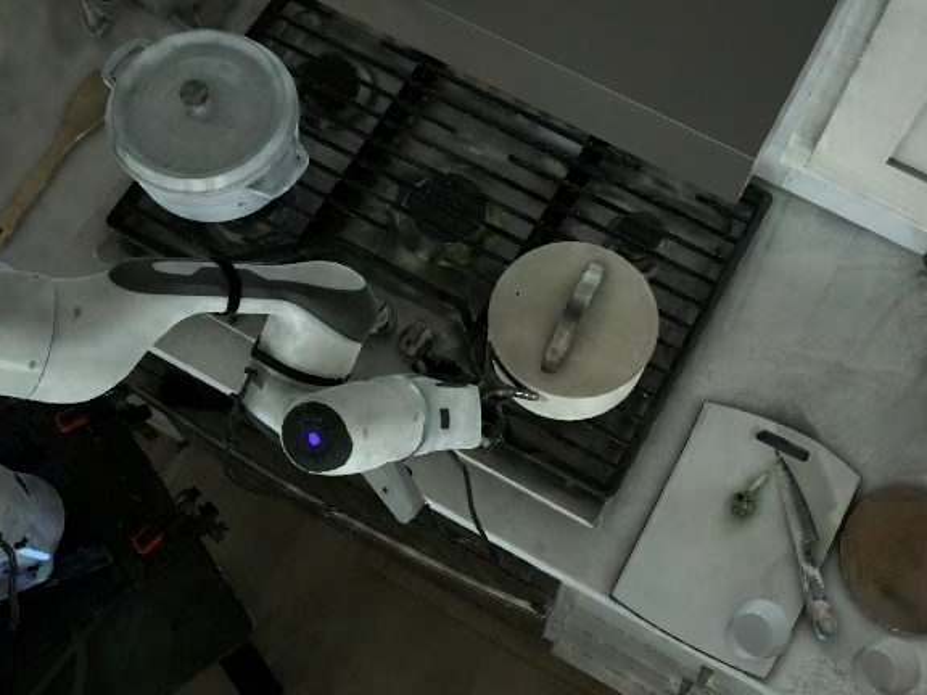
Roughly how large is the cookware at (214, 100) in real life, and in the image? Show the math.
Physical span ≈ 23.8 cm
Endpoints: (135, 179), (267, 48)
Span in the image = √((267 − 135)² + (179 − 48)²) = 186 px
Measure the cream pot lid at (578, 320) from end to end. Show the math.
Physical span ≈ 20.2 cm
Endpoints: (488, 320), (658, 320)
Span in the image = 658 − 488 = 170 px
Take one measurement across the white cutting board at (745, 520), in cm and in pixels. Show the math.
Physical span ≈ 31.0 cm
Endpoints: (684, 644), (791, 428)
Span in the image = √((791 − 684)² + (644 − 428)²) = 241 px
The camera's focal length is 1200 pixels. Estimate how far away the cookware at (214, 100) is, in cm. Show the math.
Distance = focal length × physical span / span in the image = 1200 × 23.8 / 186 = 153.5 cm
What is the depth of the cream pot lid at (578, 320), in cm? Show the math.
Distance = focal length × physical span / span in the image = 1200 × 20.2 / 170 = 142.6 cm
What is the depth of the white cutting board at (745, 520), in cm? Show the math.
Distance = focal length × physical span / span in the image = 1200 × 31.0 / 241 = 154.4 cm
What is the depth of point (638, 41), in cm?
74.3
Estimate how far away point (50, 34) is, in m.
1.744
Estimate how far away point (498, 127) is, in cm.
164.7
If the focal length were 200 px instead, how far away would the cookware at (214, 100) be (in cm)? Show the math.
Distance = focal length × physical span / span in the image = 200 × 23.8 / 186 = 25.6 cm
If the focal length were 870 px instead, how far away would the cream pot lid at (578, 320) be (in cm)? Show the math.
Distance = focal length × physical span / span in the image = 870 × 20.2 / 170 = 103.4 cm
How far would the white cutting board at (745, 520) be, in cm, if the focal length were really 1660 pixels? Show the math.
Distance = focal length × physical span / span in the image = 1660 × 31.0 / 241 = 213.5 cm
